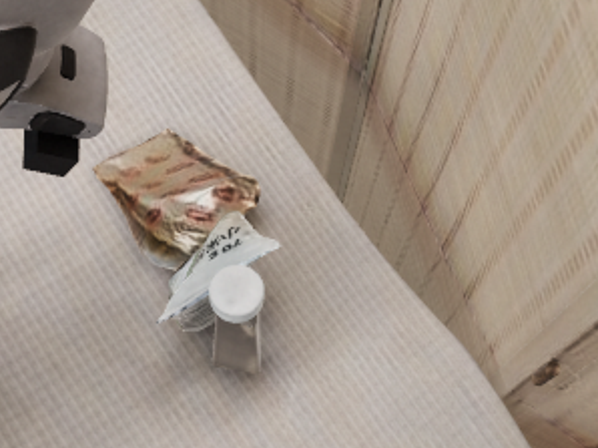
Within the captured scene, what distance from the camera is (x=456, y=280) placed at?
37.98 inches

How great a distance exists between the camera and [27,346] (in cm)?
81.7

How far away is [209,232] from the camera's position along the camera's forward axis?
32.49 inches

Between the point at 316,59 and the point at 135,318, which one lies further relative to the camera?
the point at 316,59

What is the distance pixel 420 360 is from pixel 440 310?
22.8 cm

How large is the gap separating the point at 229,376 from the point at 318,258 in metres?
0.141

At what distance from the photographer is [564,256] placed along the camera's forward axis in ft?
2.192

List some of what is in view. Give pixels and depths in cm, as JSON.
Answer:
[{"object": "white snack bag", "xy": [191, 282], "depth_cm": 73.9}, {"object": "brown snack bag", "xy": [163, 183], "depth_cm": 83.9}]

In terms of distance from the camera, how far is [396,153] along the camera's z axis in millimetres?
1147

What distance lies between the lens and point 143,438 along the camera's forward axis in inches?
31.12

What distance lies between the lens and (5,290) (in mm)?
836

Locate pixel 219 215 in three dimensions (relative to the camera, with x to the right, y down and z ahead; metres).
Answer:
(-0.070, -0.007, 0.820)

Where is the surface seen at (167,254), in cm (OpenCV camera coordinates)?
(-11.8, 2.8, 83.7)

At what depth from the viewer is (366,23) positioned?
1.154 m

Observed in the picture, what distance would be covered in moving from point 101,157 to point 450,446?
1.406 ft

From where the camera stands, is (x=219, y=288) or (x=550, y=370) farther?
(x=550, y=370)

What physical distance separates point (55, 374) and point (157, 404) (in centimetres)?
9.3
